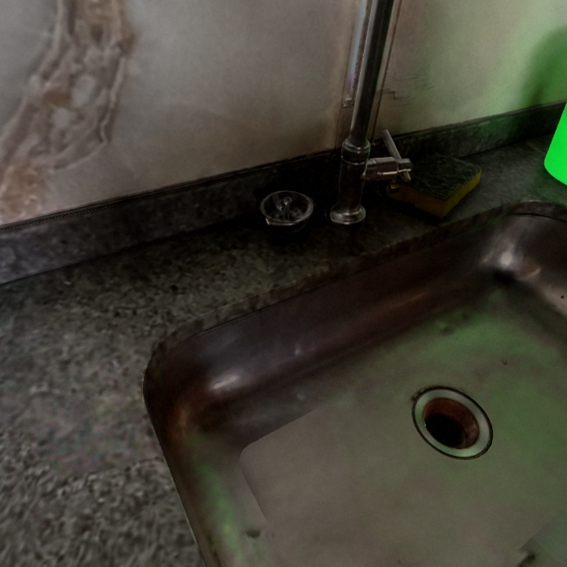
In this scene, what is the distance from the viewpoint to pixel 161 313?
1.080 feet

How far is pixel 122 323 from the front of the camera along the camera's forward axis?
319 mm

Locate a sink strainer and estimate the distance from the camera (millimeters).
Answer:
(294, 205), 438 millimeters

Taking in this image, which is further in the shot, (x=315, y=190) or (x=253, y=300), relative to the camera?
(x=315, y=190)

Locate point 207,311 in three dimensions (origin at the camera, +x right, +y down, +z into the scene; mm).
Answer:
(-63, 23, 333)

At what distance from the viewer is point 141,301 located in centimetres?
33.8

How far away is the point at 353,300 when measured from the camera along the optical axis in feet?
1.420

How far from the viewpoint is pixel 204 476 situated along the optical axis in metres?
0.353

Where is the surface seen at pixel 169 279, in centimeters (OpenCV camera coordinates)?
(-10.1, -0.3, 35.9)

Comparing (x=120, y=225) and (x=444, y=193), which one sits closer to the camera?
(x=120, y=225)

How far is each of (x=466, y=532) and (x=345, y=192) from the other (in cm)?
32.8

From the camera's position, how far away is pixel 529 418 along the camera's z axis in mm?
426

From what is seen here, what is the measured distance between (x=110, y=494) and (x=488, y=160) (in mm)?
608

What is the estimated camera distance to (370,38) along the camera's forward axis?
0.326 m

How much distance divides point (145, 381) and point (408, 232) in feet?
0.992

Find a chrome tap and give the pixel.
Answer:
(347, 207)

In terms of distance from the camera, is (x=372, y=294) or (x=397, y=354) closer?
(x=372, y=294)

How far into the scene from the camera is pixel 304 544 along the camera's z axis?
328 millimetres

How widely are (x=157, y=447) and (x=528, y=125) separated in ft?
2.241
